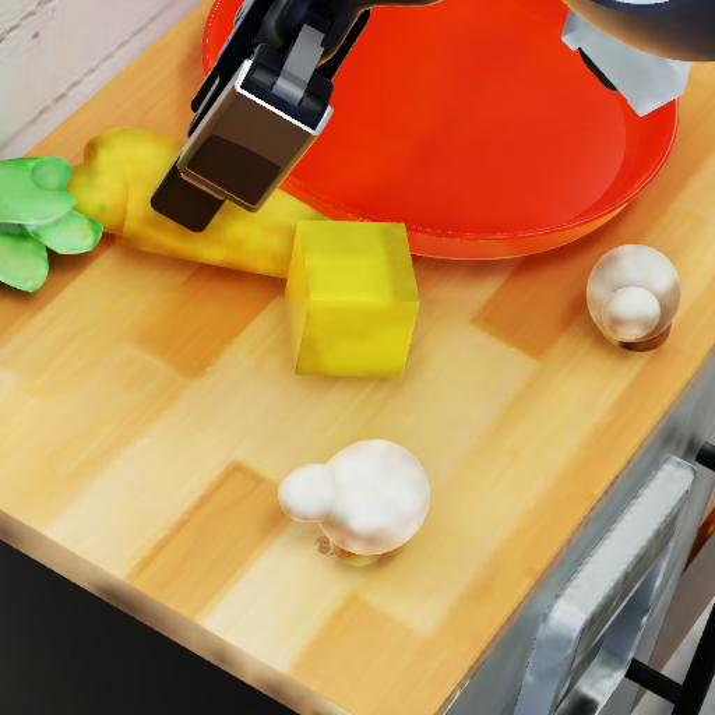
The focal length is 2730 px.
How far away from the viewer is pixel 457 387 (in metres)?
0.95

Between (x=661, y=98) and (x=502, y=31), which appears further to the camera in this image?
(x=502, y=31)

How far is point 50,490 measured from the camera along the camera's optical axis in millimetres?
886

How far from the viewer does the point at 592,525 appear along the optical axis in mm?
1035

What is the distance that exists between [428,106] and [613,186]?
7.8 cm

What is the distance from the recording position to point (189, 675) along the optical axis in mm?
959

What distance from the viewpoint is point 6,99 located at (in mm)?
963

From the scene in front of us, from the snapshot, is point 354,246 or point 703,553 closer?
point 354,246

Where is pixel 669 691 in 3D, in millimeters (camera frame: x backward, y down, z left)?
(-1272, 156, -145)

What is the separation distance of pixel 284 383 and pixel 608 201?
161mm

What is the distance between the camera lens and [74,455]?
2.946 ft

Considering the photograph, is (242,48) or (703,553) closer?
(242,48)

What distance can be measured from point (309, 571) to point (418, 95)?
242 mm

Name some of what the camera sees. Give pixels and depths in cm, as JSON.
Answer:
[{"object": "yellow block", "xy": [367, 263], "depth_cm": 92.8}]

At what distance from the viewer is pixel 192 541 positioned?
2.887 ft

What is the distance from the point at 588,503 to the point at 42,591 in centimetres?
20.2

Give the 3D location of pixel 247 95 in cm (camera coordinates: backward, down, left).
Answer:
(-83.8, -8.0, 3.4)

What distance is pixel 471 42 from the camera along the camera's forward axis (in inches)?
42.33
